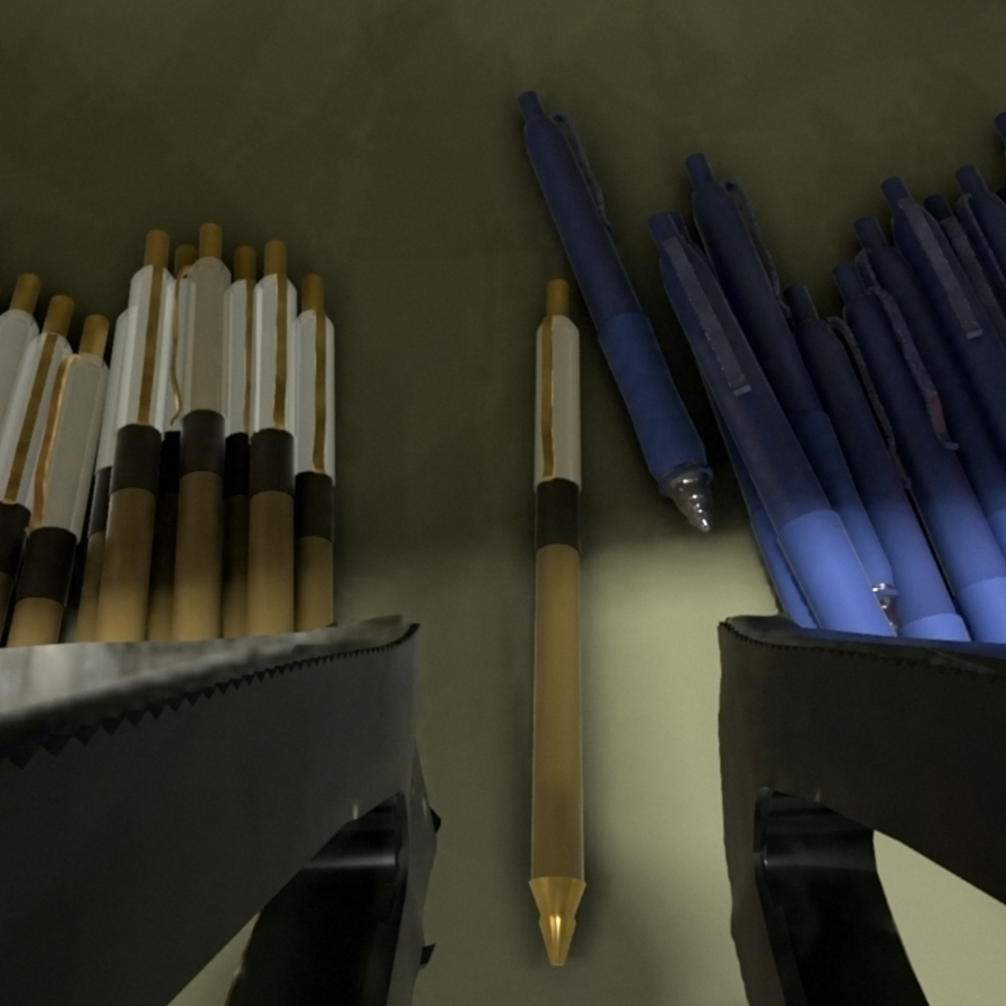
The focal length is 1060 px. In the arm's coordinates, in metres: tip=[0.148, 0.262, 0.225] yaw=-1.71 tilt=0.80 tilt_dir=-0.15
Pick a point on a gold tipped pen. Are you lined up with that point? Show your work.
Gold tipped pen: pixel (559, 715)
Going straight down, the gripper lands at: (527, 973)
Gap right in the image ≈ 0.007 m
Gap up in the image ≈ 0.039 m
Image right, in the arm's axes = (cos(yaw), sin(yaw)) = (cos(-1.71), sin(-1.71)) = (-0.139, -0.990)
Image up, in the arm's axes = (-sin(yaw), cos(yaw)) = (0.990, -0.139)
Move = gap right × image right + gap up × image up = 0.007 × (-0.139, -0.990) + 0.039 × (0.990, -0.139) = (0.038, -0.012) m
New position = tip + move = (0.148, 0.262) + (0.038, -0.012) = (0.186, 0.250) m
Distance to move = √(0.038² + (-0.012)²) = 0.040 m
Lined up (within 0.02 m)? 0.040 ≥ 0.02, so no
